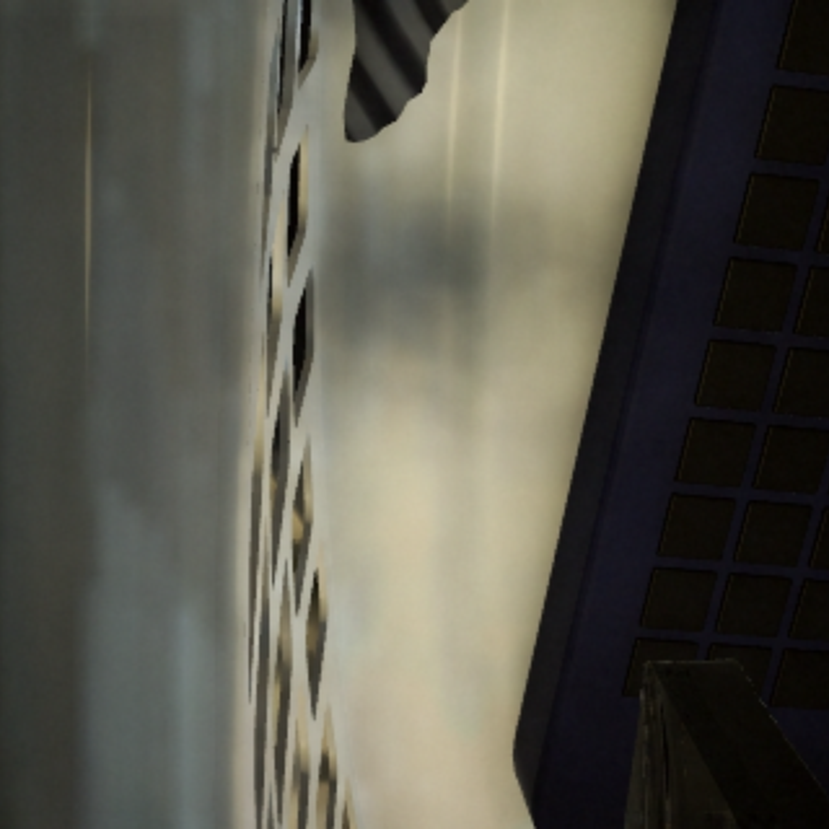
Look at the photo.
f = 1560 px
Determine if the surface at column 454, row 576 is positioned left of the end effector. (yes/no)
no
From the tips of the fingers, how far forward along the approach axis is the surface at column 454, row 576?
roughly 23.8 centimetres
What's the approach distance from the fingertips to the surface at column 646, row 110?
roughly 23.7 centimetres
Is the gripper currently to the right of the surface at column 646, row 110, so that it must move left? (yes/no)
no
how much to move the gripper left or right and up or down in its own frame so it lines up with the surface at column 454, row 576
right 7.2 centimetres; down 10.9 centimetres
